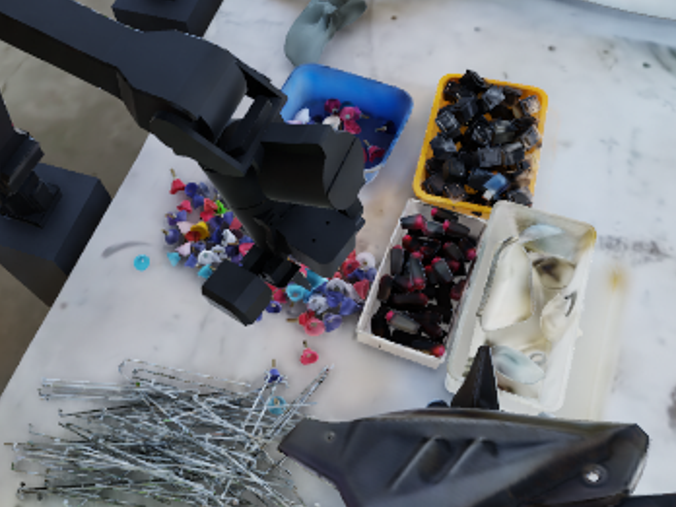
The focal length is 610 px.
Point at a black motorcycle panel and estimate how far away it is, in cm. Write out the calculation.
Location: (397, 494)
Opposite edges: (344, 501), (648, 457)
Span in the image = √((648 - 344)² + (501 - 457)²) = 307 px
Real span ≈ 26.7 cm
Distance from the camera = focal length · real span / span in the image = 610 · 26.7 / 307 = 53.1 cm
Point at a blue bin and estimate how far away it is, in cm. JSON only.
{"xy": [354, 88], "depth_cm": 86.2}
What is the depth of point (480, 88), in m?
0.825
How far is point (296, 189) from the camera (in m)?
0.440
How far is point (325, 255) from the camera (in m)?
0.498
